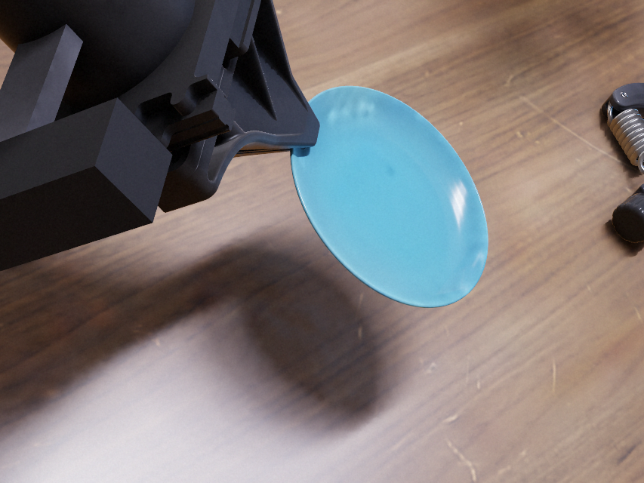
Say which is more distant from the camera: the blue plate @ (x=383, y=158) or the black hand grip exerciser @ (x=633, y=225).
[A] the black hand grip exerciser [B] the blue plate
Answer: [A] the black hand grip exerciser
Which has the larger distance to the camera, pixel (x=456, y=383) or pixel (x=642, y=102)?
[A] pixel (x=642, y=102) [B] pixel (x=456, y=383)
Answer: [A] pixel (x=642, y=102)
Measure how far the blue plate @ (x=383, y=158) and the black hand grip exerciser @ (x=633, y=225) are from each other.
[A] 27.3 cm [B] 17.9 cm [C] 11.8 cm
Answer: [B] 17.9 cm
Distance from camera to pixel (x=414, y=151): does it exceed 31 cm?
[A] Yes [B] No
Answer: [A] Yes
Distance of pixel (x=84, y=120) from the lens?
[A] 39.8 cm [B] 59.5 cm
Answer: [A] 39.8 cm
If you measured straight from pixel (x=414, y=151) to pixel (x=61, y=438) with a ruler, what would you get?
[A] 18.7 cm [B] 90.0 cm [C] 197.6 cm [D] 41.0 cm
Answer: [A] 18.7 cm
